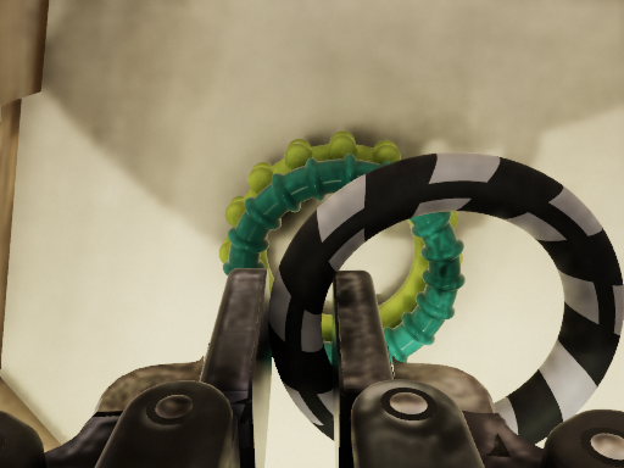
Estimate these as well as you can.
[request] What distance is the point at (x=496, y=252) from the camera at? A rough figure will do. Write numbers in words.
[reply] seven inches
[request] ok so the point at (x=324, y=37) and the point at (x=456, y=157), which one is further away from the camera in this shot
[reply] the point at (x=324, y=37)
[request] Between the dark green ring seen at (x=317, y=174) and the point at (x=14, y=345), which is nearer the lens?
[reply] the dark green ring seen at (x=317, y=174)
